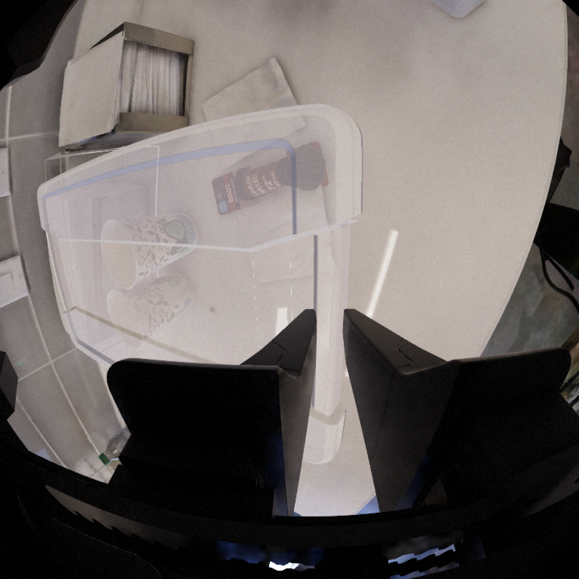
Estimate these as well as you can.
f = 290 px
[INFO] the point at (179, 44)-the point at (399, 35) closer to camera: point at (399, 35)
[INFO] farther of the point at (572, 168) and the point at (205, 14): point at (572, 168)
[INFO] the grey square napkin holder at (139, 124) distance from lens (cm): 26.6
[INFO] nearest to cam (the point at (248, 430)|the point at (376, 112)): point at (248, 430)
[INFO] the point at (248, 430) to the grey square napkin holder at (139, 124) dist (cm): 34.8
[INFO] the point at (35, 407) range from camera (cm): 39.2
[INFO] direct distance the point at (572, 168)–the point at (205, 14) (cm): 118.9
